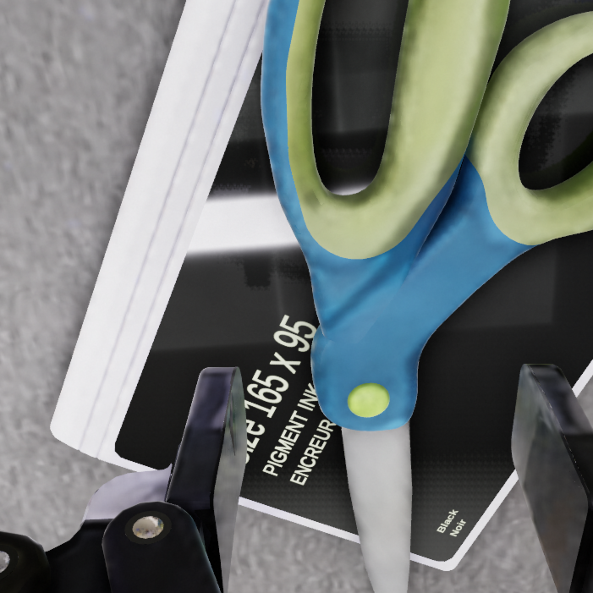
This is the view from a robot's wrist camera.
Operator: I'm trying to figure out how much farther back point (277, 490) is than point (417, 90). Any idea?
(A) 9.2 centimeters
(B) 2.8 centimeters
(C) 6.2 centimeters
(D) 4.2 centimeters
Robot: C
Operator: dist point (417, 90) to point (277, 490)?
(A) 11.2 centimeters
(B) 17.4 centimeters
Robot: A
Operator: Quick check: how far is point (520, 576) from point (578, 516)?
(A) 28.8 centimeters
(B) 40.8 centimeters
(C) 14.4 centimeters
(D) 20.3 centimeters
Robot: C
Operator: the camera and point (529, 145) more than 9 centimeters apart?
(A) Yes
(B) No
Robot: A
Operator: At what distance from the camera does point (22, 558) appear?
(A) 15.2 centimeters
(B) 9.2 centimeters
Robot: B
